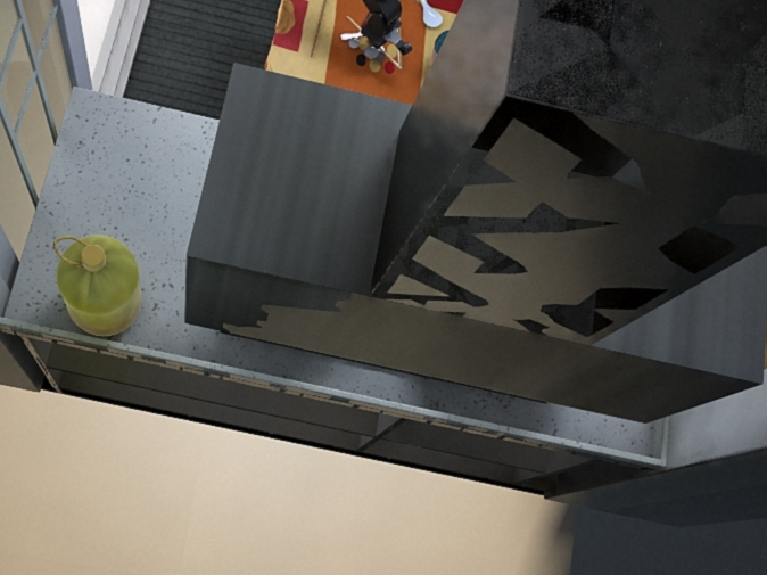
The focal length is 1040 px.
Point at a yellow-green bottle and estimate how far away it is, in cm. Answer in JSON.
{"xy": [104, 297], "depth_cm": 209.6}
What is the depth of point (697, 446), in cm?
226.7
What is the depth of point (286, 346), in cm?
239.6
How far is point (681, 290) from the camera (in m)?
1.293
